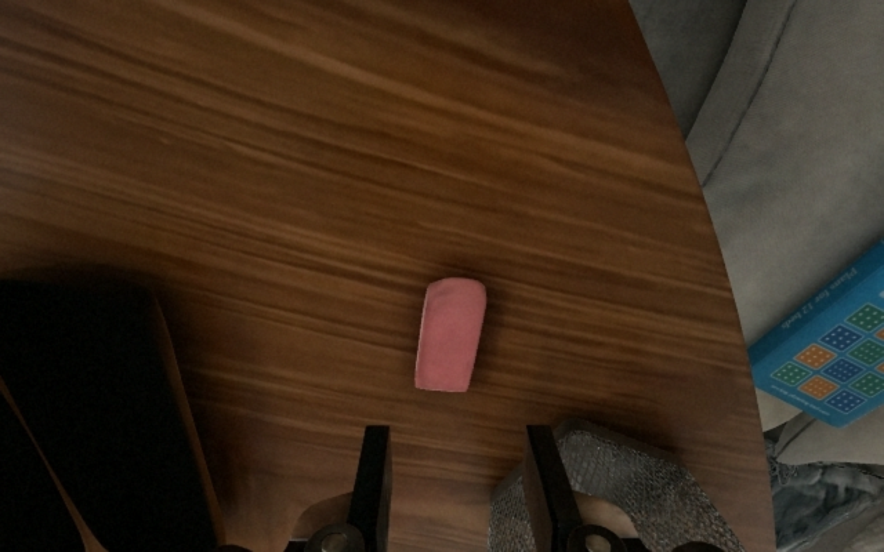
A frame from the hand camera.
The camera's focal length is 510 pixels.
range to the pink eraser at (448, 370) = 189 mm
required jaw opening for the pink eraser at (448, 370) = 21 mm
